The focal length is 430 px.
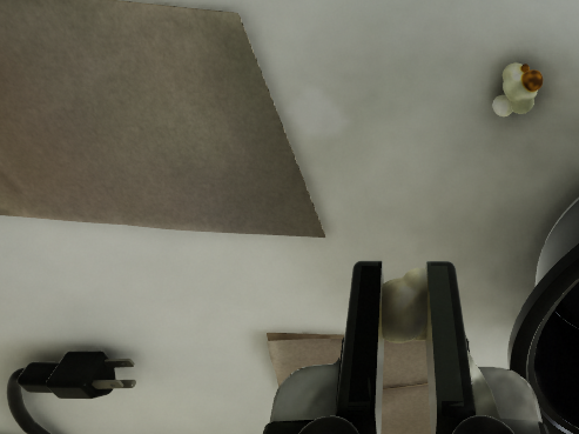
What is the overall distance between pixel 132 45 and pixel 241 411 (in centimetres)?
25.7

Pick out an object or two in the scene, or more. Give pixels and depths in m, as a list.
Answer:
- brown square (36,146): 0.215 m
- black power cord (38,376): 0.313 m

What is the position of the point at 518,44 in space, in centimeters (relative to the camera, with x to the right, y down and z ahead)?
(8.5, -6.4, 13.6)

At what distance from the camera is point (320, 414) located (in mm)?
83

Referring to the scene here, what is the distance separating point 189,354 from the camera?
0.302 m

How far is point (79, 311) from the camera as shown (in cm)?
29.1

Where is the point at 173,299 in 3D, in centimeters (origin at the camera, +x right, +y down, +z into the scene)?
(-5.6, 4.2, 27.0)

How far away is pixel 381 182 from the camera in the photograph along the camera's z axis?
190mm

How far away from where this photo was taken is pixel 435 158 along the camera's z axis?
0.574 ft

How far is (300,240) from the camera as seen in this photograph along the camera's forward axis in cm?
22.2

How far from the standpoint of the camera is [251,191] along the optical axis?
0.206m

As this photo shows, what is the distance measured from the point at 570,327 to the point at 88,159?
253mm

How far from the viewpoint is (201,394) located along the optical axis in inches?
12.99
